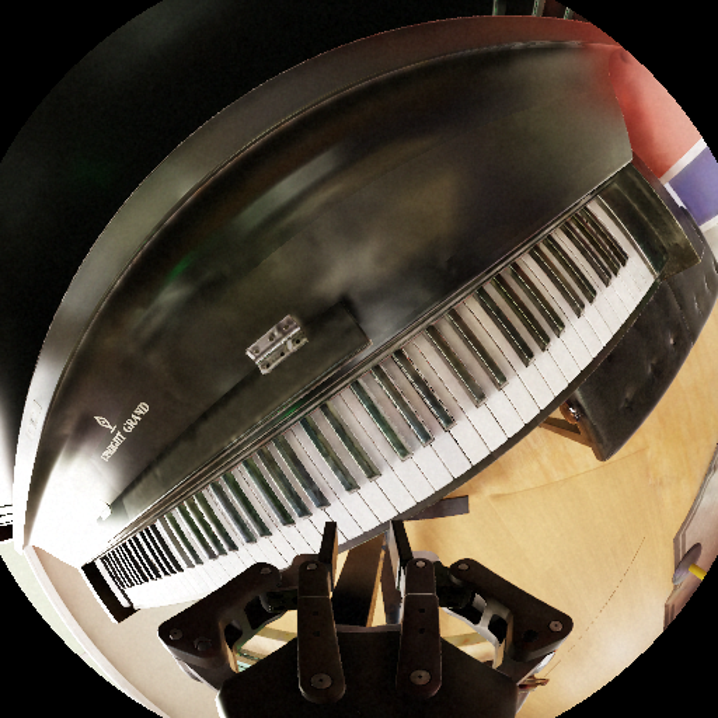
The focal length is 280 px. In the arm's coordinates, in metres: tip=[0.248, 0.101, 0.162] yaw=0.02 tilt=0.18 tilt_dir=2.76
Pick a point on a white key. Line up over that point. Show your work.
White key: at (567, 368)
Spot straight below the gripper: (384, 462)
Gap right in the image ≈ 0.207 m
Gap up in the image ≈ 0.097 m
Image right, in the arm's axes = (cos(yaw), sin(yaw)) = (cos(0.02), sin(0.02)) = (1.000, 0.020)
Image up, in the arm's axes = (-sin(yaw), cos(yaw)) = (-0.020, 1.000)
Move = gap right * image right + gap up * image up = 0.207 * (1.000, 0.020) + 0.097 * (-0.020, 1.000) = (0.205, 0.101) m
New position = tip + move = (0.248, 0.101) + (0.205, 0.101) = (0.453, 0.202) m
Distance to move = sqrt(0.205^2 + 0.101^2) = 0.229 m
Lined up to begin with (within 0.02 m)? 0.229 >= 0.02, so no
